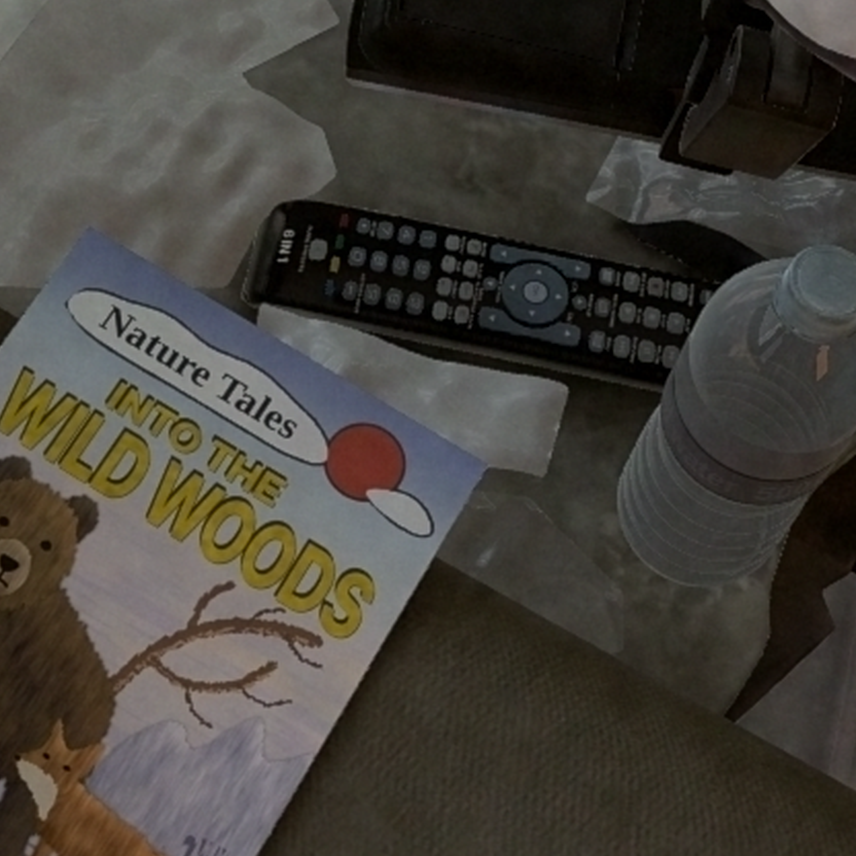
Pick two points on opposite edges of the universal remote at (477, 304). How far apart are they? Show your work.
True span ≈ 4.8 cm
Endpoints: (468, 351), (492, 234)
Apparent span = sqrt((492 - 468)^2 + (351 - 234)^2) = 119 px
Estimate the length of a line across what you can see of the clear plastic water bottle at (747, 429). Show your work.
True span ≈ 6.1 cm
Endpoints: (666, 381), (826, 475)
Apparent span = sqrt((826 - 666)^2 + (475 - 381)^2) = 186 px
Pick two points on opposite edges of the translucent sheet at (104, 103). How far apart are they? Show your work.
True span ≈ 13.1 cm
Endpoints: (26, 27), (248, 244)
Apparent span = sqrt((248 - 26)^2 + (244 - 27)^2) = 310 px
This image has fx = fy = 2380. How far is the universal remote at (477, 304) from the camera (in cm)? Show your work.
Distance = focal length * true span / apparent span = 2380 * 4.8 / 119 = 96.0 cm
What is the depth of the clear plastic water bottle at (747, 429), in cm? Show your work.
Distance = focal length * true span / apparent span = 2380 * 6.1 / 186 = 78.1 cm
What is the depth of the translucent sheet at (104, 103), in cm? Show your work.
Distance = focal length * true span / apparent span = 2380 * 13.1 / 310 = 100.6 cm
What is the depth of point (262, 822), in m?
0.686
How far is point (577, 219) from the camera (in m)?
0.962
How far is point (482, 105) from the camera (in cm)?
69.0
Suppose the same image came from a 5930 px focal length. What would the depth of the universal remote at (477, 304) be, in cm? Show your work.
Distance = focal length * true span / apparent span = 5930 * 4.8 / 119 = 239.2 cm
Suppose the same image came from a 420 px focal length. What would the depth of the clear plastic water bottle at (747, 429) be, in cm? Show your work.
Distance = focal length * true span / apparent span = 420 * 6.1 / 186 = 13.8 cm
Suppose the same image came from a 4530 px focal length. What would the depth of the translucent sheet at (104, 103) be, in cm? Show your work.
Distance = focal length * true span / apparent span = 4530 * 13.1 / 310 = 191.4 cm
